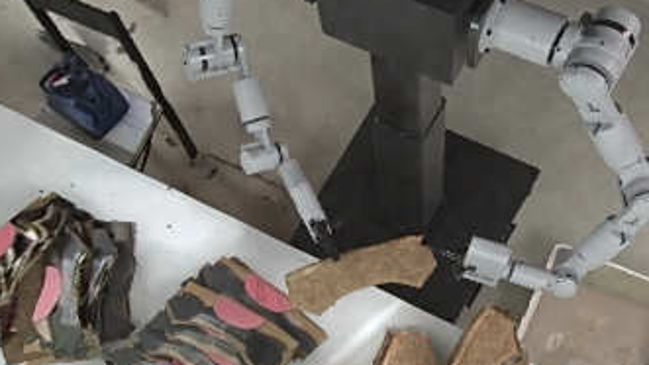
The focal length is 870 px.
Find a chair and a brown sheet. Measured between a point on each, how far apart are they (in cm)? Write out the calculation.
Chair: pixel (130, 148), depth ≈ 278.7 cm
Brown sheet: pixel (367, 263), depth ≈ 200.6 cm
Difference in the image plane ≈ 78.0 cm
Depth difference = 278.7 − 200.6 = 78.1 cm
Straight-line distance = √(difference in the image plane² + depth difference²) = √(78.0² + 78.1²) = 110.4 cm
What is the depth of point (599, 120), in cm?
162.4
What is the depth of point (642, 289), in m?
2.67
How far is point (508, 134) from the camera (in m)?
3.01
